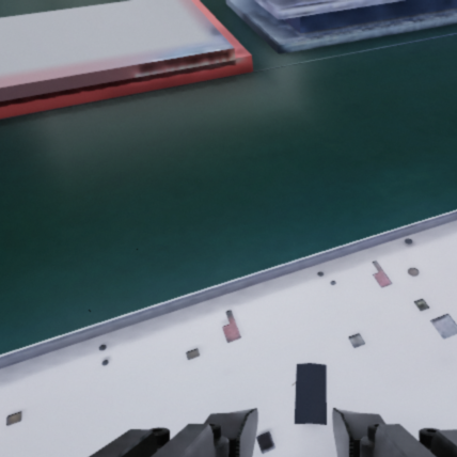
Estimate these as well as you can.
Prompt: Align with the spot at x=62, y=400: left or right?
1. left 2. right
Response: 1.

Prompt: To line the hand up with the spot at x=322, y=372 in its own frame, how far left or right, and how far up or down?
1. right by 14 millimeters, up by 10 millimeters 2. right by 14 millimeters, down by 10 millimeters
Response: 1.

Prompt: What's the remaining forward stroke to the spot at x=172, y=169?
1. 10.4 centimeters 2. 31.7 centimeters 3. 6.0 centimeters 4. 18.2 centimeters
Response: 2.

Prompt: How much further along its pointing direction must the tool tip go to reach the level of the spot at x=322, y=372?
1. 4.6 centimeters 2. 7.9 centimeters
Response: 1.

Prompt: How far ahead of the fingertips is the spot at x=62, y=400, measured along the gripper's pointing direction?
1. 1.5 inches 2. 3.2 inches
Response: 1.

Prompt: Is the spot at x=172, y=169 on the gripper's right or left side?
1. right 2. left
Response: 2.

